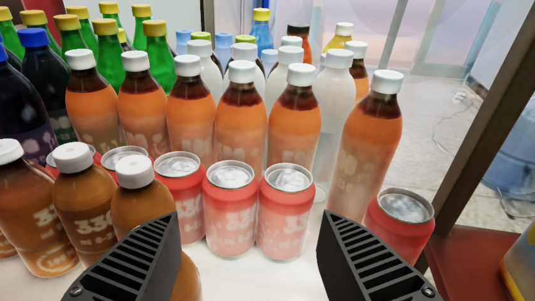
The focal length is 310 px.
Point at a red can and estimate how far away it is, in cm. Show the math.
Position in the image: (280, 239)
Edge pixels: (282, 259), (288, 163)
Size in pixels = sqrt((288 - 282)^2 + (259 - 163)^2) = 96 px
Real size: about 12.0 cm
Distance from the camera = focal length * real size / size in pixels = 310 * 12.0 / 96 = 38.8 cm
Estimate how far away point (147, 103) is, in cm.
37.2
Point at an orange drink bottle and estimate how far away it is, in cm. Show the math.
Position in the image: (294, 144)
Edge pixels: (267, 126), (320, 129)
Size in pixels = sqrt((320 - 267)^2 + (129 - 126)^2) = 53 px
Real size: about 6.4 cm
Distance from the camera = focal length * real size / size in pixels = 310 * 6.4 / 53 = 37.4 cm
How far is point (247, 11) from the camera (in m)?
1.63
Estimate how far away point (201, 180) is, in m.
0.36
